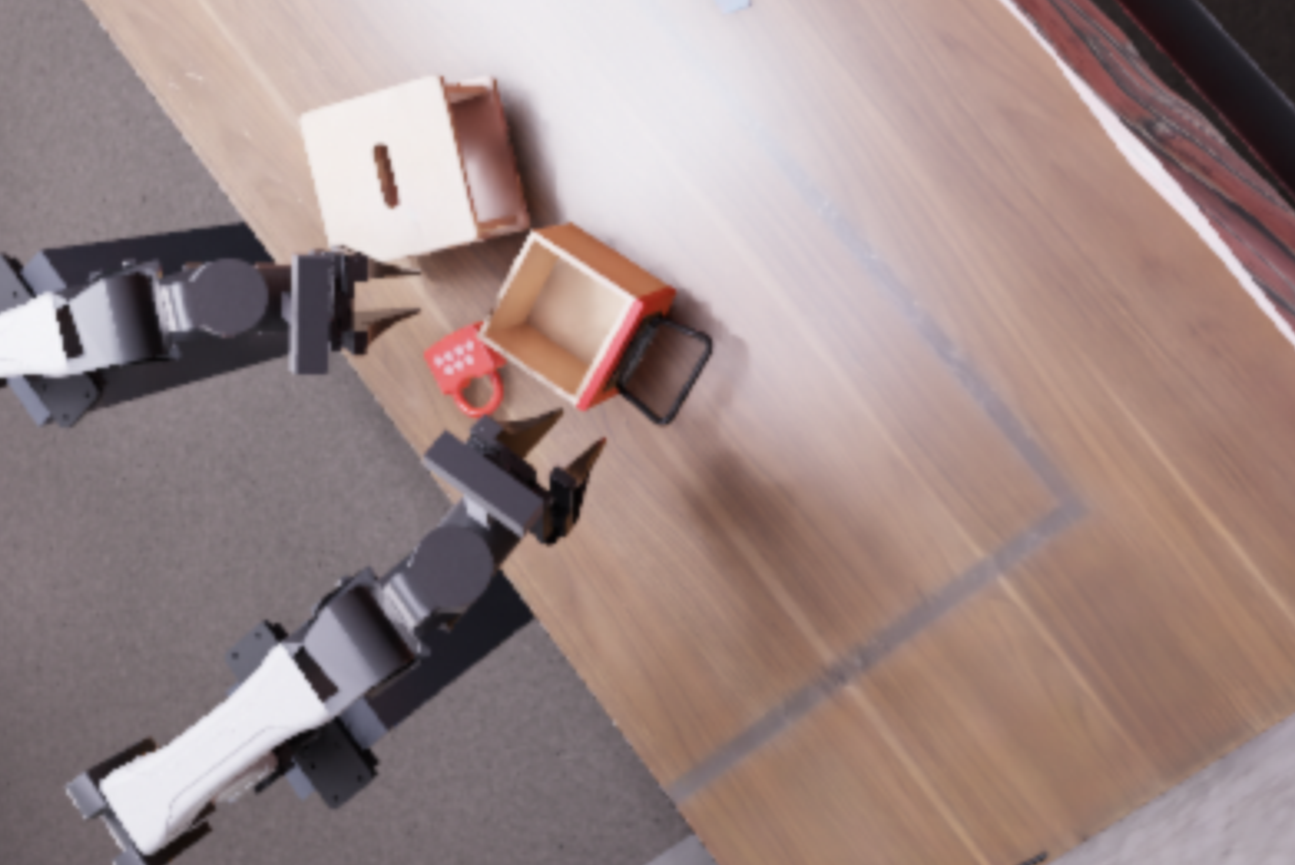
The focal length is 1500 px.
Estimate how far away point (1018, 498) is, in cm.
127.0
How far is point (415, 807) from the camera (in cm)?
255.9
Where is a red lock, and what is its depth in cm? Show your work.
Position in the image: (452, 359)
Opposite edges: (448, 334), (496, 410)
Apparent size = √((496 - 448)² + (410 - 334)²) = 90 px
Physical size ≈ 8.5 cm
Distance from the camera = focal length × physical size / apparent size = 1500 × 8.5 / 90 = 141.7 cm
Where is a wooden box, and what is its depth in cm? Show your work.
Position in the image: (465, 190)
Opposite edges: (318, 191), (509, 145)
Apparent size = √((509 - 318)² + (191 - 145)²) = 196 px
Physical size ≈ 18.1 cm
Distance from the camera = focal length × physical size / apparent size = 1500 × 18.1 / 196 = 138.5 cm
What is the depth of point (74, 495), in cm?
276.5
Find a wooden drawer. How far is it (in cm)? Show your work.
Position in the image: (561, 289)
Opposite edges: (510, 272), (692, 390)
Apparent size = √((692 - 510)² + (390 - 272)²) = 217 px
Physical size ≈ 19.2 cm
Distance from the camera = focal length × physical size / apparent size = 1500 × 19.2 / 217 = 132.7 cm
